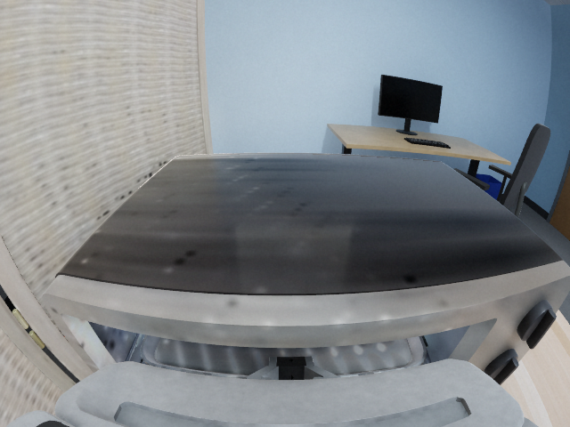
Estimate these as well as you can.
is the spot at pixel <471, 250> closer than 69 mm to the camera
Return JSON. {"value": false}
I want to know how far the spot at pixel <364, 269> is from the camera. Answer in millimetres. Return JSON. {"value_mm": 136}
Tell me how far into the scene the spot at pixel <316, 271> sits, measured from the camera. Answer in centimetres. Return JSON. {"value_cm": 13.4}
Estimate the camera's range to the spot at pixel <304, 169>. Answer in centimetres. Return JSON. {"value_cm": 27.5}
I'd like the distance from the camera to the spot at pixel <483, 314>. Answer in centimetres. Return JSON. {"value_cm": 11.1}
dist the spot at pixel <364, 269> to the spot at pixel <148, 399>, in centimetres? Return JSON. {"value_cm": 12.8}
